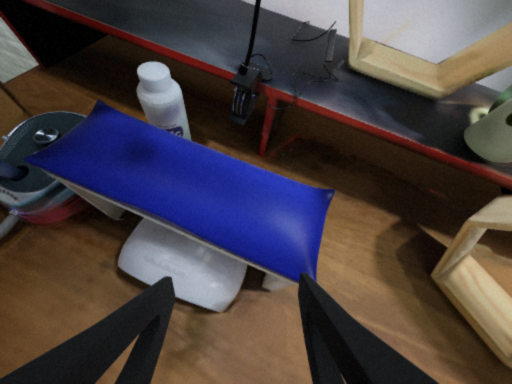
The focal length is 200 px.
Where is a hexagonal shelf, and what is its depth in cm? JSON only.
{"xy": [434, 85], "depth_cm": 33.7}
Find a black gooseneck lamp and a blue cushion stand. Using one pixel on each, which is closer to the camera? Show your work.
Black gooseneck lamp: at (248, 70), depth ≈ 26.9 cm
Blue cushion stand: at (257, 204), depth ≈ 19.6 cm
Comparison: 19.6 < 26.9
Closer: blue cushion stand
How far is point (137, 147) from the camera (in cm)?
21.2
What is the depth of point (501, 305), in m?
0.329
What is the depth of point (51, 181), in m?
0.265
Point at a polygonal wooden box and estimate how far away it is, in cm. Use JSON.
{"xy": [473, 292], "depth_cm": 33.6}
